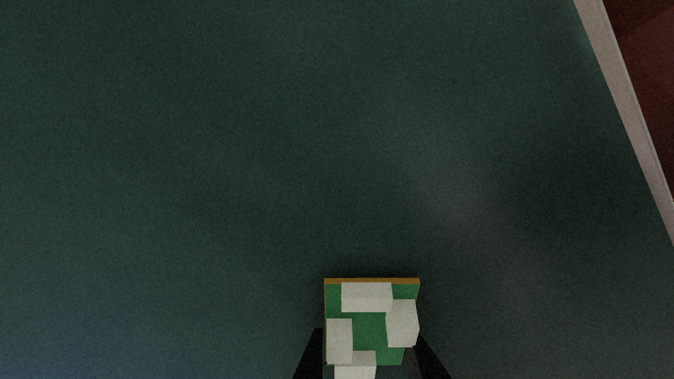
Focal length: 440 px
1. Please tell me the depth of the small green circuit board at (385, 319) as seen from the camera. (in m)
0.078 m
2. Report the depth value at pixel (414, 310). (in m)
0.073 m
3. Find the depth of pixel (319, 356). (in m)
0.071 m
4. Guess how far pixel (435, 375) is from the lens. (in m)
0.066 m
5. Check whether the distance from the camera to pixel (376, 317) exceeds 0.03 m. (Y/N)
Y
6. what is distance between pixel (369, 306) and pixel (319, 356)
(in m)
0.011 m
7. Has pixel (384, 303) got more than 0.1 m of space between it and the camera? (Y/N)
N
